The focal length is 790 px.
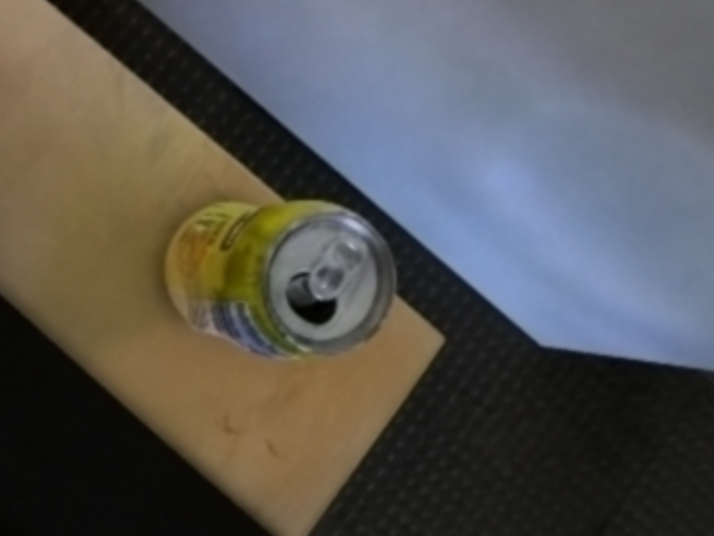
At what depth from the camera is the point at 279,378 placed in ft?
1.384

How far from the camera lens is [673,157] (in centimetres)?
82.8

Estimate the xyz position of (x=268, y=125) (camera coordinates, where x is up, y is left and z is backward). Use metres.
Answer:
(0.220, 0.147, -1.225)

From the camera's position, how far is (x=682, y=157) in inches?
32.36

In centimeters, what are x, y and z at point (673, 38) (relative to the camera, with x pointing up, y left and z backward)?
(17.5, -21.4, -69.8)

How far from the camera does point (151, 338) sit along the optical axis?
0.389 meters

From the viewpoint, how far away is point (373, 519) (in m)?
1.311

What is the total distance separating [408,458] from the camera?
1.337 m

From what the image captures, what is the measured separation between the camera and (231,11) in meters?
1.001

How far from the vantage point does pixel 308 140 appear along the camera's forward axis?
4.006 ft

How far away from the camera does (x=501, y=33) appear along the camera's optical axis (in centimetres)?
78.7
